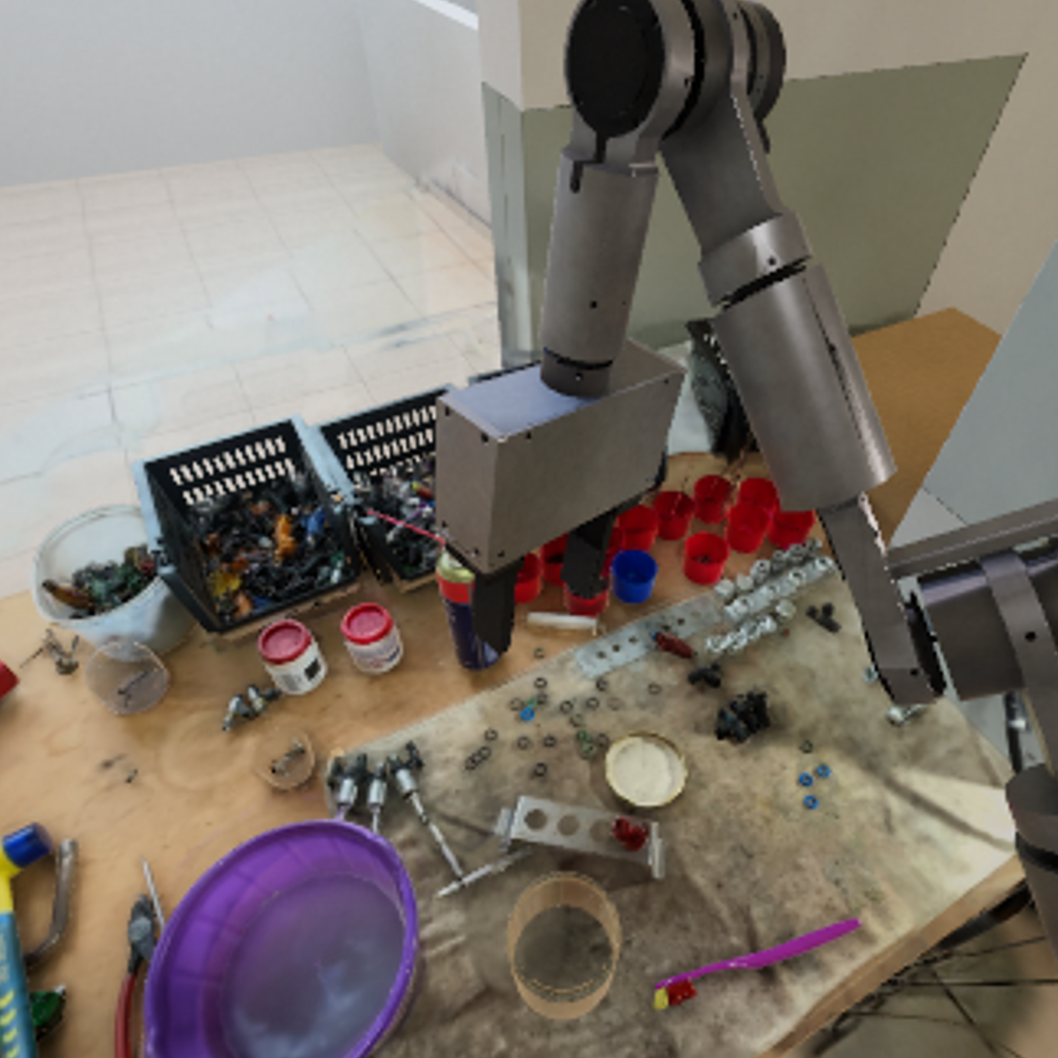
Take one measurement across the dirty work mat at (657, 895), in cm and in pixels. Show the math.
Actual size ≈ 40.5 cm
Opposite edges: (521, 675), (756, 1055)
Size in the image = √((756 − 521)² + (1055 − 675)²) = 447 px
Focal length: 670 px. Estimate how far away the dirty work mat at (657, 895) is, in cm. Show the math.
Distance = focal length × actual size ÷ size in the image = 670 × 40.5 ÷ 447 = 60.7 cm
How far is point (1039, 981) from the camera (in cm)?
139.2
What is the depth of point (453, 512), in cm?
34.5
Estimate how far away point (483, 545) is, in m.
0.338
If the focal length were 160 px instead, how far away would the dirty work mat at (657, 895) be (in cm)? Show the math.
Distance = focal length × actual size ÷ size in the image = 160 × 40.5 ÷ 447 = 14.5 cm
